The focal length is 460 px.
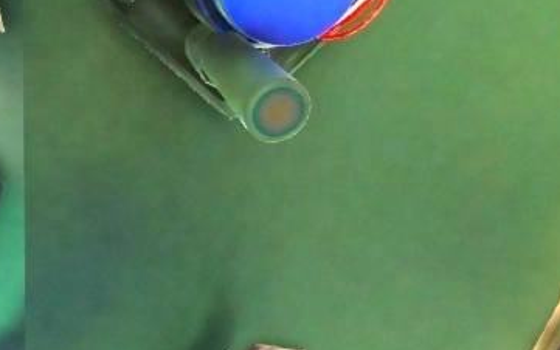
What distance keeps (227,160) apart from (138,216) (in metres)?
0.055

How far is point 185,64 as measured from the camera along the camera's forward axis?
7.94 inches

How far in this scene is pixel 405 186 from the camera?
29.7 cm

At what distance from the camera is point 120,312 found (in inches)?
10.57

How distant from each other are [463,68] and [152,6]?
0.167 metres

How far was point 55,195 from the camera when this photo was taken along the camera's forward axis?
21.4 centimetres

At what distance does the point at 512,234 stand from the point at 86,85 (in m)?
0.286

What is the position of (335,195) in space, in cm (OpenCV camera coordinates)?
(2.7, 1.0, 28.1)

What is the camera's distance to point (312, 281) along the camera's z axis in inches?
12.24

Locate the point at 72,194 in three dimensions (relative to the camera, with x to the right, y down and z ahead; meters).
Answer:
(-0.104, 0.011, 0.217)

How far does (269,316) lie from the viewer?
1.031ft

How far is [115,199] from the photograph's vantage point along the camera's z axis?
22.8cm

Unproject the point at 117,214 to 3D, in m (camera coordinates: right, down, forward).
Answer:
(-0.086, 0.021, 0.233)

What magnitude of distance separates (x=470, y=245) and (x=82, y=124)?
0.257 meters

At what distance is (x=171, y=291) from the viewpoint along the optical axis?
0.275 m

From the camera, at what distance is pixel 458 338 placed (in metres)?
0.393

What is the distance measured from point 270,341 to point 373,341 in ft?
0.249
